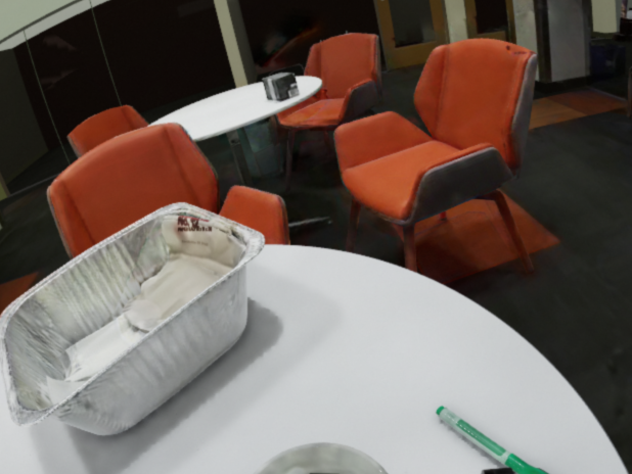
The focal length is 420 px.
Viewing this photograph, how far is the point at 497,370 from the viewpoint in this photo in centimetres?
33.8

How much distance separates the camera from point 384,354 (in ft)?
1.29

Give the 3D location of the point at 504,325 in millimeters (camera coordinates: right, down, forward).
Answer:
(186, 91, 378)

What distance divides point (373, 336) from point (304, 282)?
13.8 cm

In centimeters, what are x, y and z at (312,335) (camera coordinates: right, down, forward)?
(-0.5, 10.7, 44.3)

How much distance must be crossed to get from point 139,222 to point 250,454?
0.37 m

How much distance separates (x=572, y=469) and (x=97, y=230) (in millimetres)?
1351

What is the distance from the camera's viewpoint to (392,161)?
143.8 centimetres

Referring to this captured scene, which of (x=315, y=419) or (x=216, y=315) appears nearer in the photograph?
(x=315, y=419)

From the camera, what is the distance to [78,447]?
367mm

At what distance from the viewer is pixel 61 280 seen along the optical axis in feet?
1.62

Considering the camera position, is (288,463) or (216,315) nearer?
(288,463)

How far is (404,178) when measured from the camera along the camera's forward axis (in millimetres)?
1312

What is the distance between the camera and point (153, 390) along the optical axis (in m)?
0.38

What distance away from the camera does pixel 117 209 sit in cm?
126.0

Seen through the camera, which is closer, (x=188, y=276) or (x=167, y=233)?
(x=188, y=276)

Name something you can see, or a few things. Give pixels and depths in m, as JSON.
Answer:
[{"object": "silver foil tray", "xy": [177, 351], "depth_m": 0.389}, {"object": "orange chair", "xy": [392, 161], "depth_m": 1.438}]

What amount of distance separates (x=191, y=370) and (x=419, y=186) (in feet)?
2.70
